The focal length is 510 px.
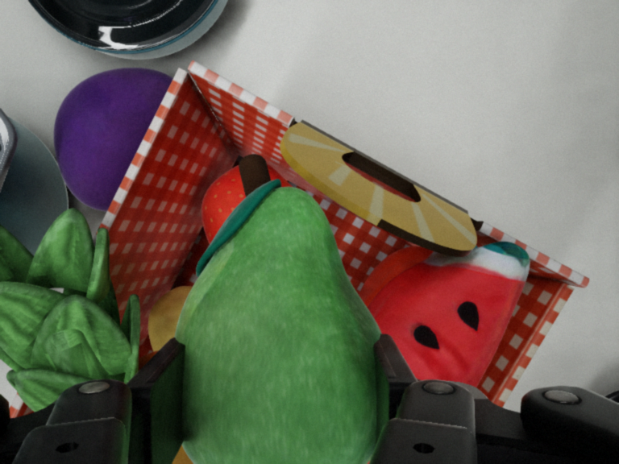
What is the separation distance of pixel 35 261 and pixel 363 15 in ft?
0.698

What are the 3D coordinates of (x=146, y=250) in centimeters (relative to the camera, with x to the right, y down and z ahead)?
(-7.7, 0.9, 24.0)

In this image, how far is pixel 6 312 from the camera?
168mm

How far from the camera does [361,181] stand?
6.94 inches

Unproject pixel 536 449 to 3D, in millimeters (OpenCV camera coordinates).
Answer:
(35, 33, 78)

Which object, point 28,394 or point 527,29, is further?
point 527,29

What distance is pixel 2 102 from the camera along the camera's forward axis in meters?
0.292

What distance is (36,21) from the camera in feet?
0.940

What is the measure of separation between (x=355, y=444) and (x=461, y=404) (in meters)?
0.037

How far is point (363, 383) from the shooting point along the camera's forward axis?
0.367 ft

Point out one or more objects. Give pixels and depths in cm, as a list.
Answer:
- green plush [266,328]: 11.5 cm

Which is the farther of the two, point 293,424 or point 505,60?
point 505,60

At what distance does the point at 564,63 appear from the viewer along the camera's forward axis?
29.0cm

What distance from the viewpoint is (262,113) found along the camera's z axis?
19.2 cm

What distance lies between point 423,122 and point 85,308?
8.09 inches

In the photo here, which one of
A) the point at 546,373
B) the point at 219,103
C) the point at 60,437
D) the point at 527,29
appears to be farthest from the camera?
the point at 546,373

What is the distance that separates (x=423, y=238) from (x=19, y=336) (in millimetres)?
140

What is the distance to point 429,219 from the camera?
0.178 m
